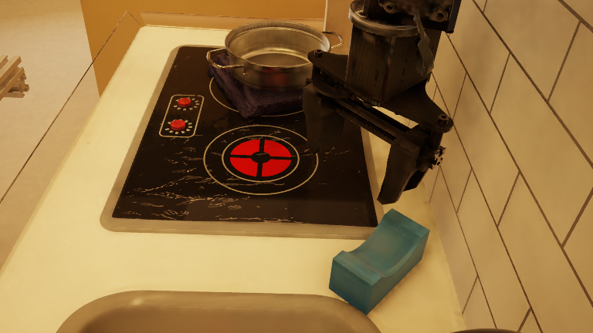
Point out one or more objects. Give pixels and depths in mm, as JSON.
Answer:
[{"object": "silver metal pot", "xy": [267, 62], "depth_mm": 518}, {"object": "purple fabric", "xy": [247, 101], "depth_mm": 462}]

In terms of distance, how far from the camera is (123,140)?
43.4cm

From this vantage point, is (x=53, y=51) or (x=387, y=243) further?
(x=53, y=51)

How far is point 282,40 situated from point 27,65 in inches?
66.46

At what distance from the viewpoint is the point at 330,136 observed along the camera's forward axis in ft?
1.119

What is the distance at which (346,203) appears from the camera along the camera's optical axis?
381mm

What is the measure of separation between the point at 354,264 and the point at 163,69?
1.032 ft

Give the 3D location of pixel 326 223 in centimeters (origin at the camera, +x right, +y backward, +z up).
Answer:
(2.0, -36.4, -4.0)

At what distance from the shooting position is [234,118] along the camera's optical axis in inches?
18.16

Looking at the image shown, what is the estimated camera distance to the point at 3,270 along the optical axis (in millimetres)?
322

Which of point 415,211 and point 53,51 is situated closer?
point 415,211

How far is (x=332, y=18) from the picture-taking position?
562 mm

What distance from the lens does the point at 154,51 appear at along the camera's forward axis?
1.846 feet

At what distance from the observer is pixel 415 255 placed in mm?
331

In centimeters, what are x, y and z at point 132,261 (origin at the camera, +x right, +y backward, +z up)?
(-10.3, -33.3, -6.0)

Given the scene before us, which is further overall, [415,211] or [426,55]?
[415,211]

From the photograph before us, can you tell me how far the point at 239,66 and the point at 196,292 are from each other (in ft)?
0.720

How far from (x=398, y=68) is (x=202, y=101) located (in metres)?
0.246
